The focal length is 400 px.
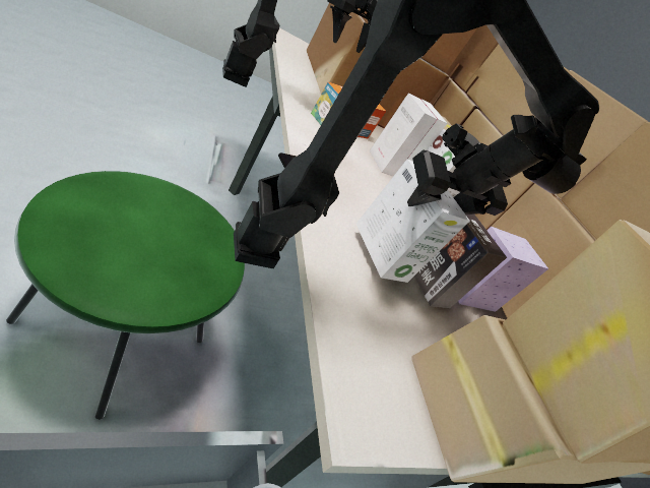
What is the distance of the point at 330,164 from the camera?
0.504 metres

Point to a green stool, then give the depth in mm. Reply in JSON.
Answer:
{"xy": [142, 284], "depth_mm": 854}

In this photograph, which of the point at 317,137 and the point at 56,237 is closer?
the point at 317,137

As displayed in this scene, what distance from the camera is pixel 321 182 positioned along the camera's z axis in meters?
0.513

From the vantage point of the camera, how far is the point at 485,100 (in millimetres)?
1152

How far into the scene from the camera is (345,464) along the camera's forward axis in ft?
1.466

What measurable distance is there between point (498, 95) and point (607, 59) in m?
1.200

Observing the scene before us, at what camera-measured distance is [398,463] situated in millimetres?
482

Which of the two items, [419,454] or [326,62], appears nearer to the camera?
[419,454]

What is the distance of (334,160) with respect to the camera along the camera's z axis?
50.1 centimetres

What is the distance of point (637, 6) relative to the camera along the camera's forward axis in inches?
70.87

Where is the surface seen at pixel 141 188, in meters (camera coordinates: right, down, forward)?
(-0.480, -0.145, 1.051)

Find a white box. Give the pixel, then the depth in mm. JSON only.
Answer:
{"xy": [407, 230], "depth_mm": 668}

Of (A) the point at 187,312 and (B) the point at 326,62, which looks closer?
(A) the point at 187,312

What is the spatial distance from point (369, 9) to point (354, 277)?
2.175 feet

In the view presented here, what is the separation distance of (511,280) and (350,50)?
2.580 ft

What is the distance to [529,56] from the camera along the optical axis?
44.4cm

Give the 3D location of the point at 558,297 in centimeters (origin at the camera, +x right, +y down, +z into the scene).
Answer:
(27.5, 6.3, 47.4)

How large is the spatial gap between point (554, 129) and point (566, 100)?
0.126ft
